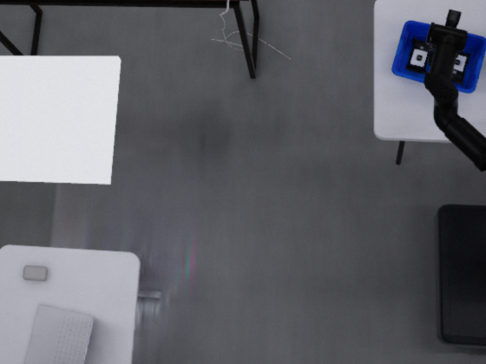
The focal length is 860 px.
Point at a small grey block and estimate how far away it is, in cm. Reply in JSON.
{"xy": [36, 274], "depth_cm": 344.7}
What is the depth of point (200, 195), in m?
4.21
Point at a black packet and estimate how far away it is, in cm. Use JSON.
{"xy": [415, 57], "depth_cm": 339.8}
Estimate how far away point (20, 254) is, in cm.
351.6
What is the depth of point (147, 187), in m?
4.26
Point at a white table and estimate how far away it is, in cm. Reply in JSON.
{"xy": [110, 277], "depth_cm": 342.1}
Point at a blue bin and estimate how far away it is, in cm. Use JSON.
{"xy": [406, 43], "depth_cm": 345.5}
